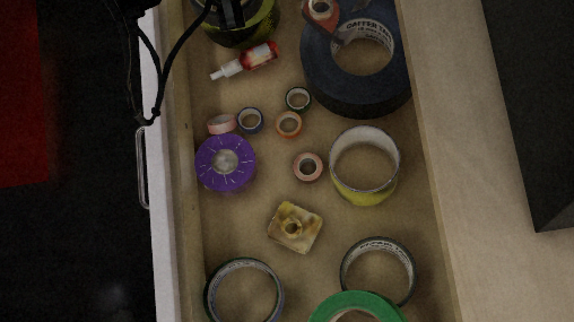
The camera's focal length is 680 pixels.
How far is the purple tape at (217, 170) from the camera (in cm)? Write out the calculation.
Real size ≈ 7.8 cm
Edge pixels: (204, 142), (249, 187)
Size in the image = √((249 - 204)² + (187 - 142)²) = 64 px
Distance = focal length · real size / size in the image = 680 · 7.8 / 64 = 82.9 cm
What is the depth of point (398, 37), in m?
0.84
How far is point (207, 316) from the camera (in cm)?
79.3
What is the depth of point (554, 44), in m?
0.53
